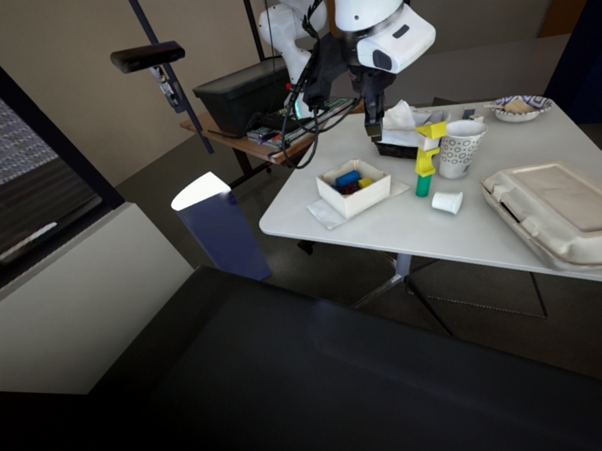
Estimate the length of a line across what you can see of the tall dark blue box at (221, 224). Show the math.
True size ≈ 66.3 cm
Opposite edges: (190, 183), (261, 279)
Size in pixels = √((261 − 190)² + (279 − 183)²) = 119 px
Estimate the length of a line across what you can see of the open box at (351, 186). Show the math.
True size ≈ 15.9 cm
Opposite edges: (325, 200), (384, 171)
Size in pixels = √((384 − 325)² + (200 − 171)²) = 66 px
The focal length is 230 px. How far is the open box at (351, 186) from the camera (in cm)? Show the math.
Distance from the camera = focal length × true size ÷ size in pixels = 230 × 15.9 ÷ 66 = 55.4 cm
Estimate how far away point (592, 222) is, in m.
0.328
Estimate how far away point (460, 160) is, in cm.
53.0
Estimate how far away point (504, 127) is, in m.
0.686
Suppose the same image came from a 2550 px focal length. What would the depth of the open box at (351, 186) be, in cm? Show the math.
Distance from the camera = focal length × true size ÷ size in pixels = 2550 × 15.9 ÷ 66 = 614.3 cm
